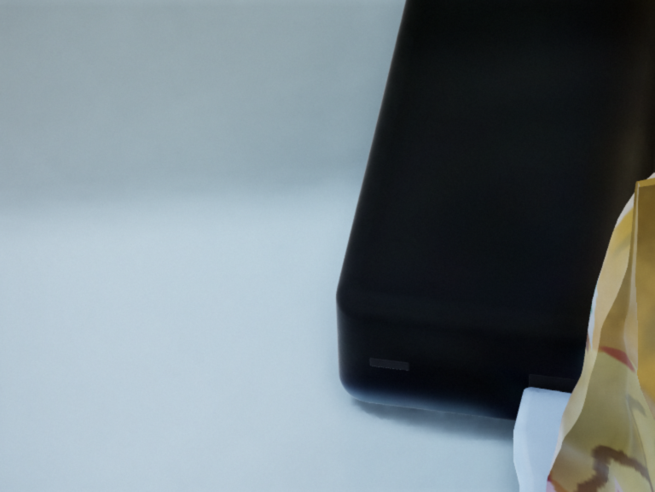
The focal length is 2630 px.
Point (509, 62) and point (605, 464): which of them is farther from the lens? point (509, 62)
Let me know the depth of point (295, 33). 67.3cm
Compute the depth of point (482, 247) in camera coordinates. 57.3cm
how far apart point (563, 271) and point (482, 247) 1.9cm
